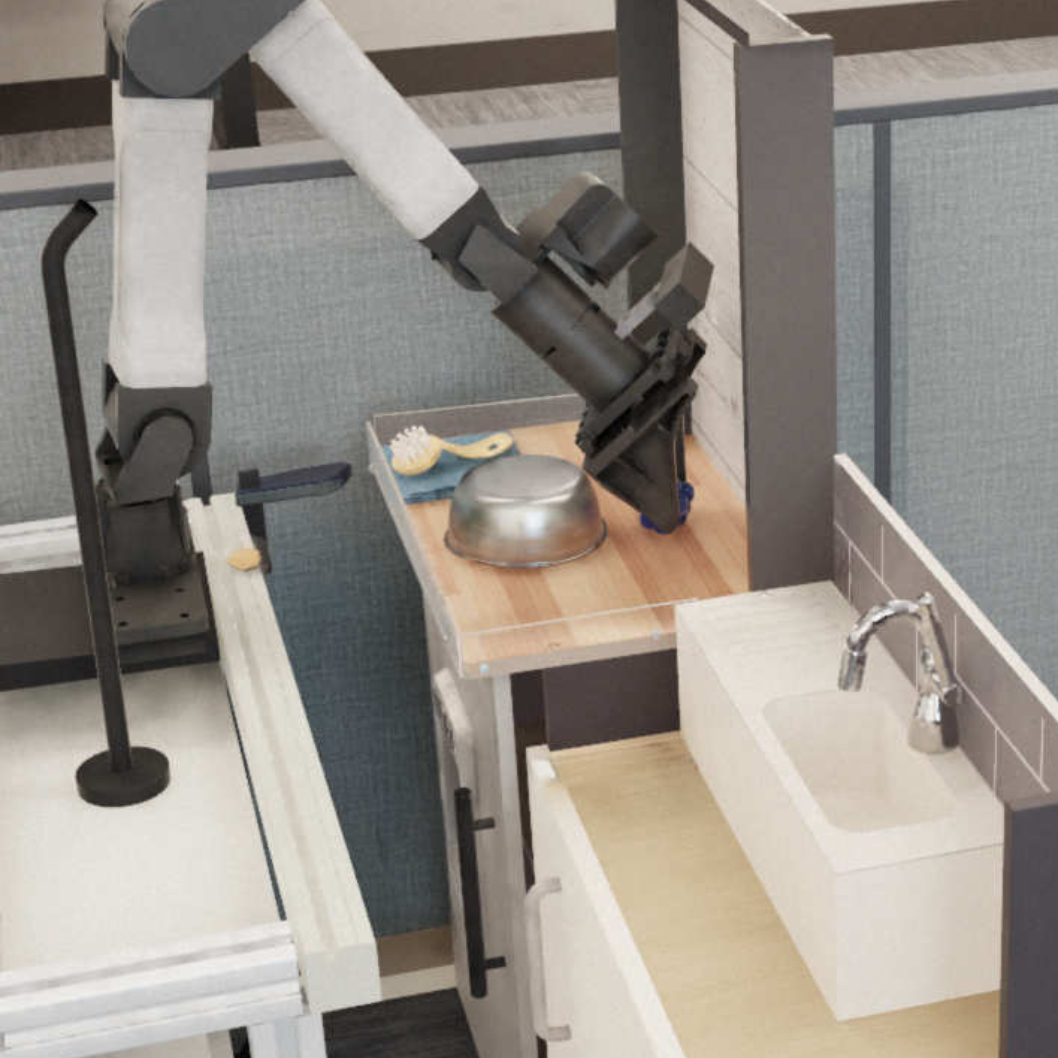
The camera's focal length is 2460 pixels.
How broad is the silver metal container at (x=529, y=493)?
I'd put it at 11cm.
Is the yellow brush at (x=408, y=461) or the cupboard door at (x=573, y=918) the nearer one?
The cupboard door is in front.
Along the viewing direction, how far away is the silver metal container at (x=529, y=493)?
Maybe 176cm.
